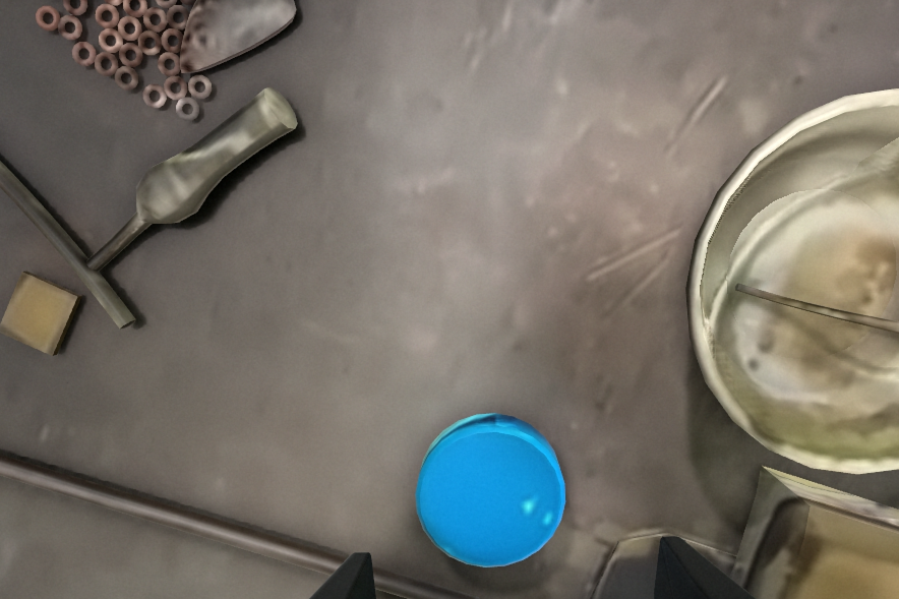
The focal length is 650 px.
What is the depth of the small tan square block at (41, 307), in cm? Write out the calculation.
Actual span ≈ 1.5 cm
Edges: (26, 344), (52, 282)
Apparent span = sqrt((52 - 26)^2 + (344 - 282)^2) = 67 px
Depth = focal length * actual span / apparent span = 650 * 1.5 / 67 = 14.6 cm
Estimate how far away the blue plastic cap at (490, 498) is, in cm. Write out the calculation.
Actual span ≈ 3.2 cm
Edges: (464, 419), (512, 563)
Apparent span = sqrt((512 - 464)^2 + (563 - 419)^2) = 152 px
Depth = focal length * actual span / apparent span = 650 * 3.2 / 152 = 13.7 cm
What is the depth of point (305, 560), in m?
0.14
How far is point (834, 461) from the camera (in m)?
0.12
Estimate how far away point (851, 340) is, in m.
0.14
